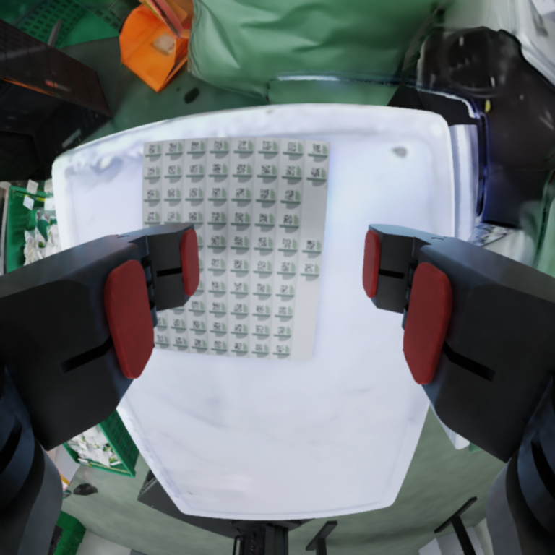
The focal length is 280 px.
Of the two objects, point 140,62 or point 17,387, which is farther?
point 140,62

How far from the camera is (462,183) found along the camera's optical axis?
0.30 meters

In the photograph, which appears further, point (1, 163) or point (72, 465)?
point (72, 465)

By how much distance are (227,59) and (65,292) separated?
2.321 ft

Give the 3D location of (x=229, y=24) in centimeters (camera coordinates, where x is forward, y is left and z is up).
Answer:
(40.6, 10.1, 53.3)

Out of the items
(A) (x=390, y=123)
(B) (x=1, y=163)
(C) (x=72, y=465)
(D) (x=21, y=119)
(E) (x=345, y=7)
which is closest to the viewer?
(A) (x=390, y=123)

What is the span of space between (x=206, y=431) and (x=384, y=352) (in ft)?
0.73

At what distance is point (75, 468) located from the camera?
107.0cm

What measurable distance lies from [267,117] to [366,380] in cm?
26.0

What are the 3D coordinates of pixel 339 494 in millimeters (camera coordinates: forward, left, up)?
(331, -96, -336)

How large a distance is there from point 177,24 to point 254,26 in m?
0.28

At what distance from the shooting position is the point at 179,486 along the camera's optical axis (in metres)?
0.33

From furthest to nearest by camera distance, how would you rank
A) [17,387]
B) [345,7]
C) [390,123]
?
[345,7], [390,123], [17,387]

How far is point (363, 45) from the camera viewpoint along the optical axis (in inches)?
14.65

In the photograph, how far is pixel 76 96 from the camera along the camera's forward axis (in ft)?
1.69

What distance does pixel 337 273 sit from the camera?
0.756ft

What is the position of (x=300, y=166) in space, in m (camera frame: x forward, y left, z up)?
(0.202, -0.018, 0.085)

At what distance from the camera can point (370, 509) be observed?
34.5 cm

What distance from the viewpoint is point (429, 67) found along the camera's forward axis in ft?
1.25

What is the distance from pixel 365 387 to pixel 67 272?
0.919ft

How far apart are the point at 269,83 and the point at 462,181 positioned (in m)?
0.47

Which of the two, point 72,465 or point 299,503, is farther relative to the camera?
point 72,465

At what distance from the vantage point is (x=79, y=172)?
0.20m
